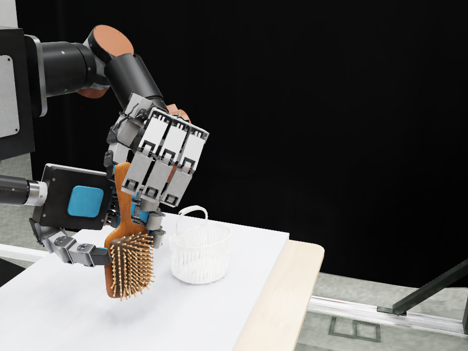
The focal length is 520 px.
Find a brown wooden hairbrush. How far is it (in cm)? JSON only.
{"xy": [121, 277], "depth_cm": 88.4}
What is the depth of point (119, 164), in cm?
83.4
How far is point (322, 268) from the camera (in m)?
2.358
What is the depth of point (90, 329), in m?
0.929
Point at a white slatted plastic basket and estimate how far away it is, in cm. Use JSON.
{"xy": [213, 273], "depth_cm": 109.6}
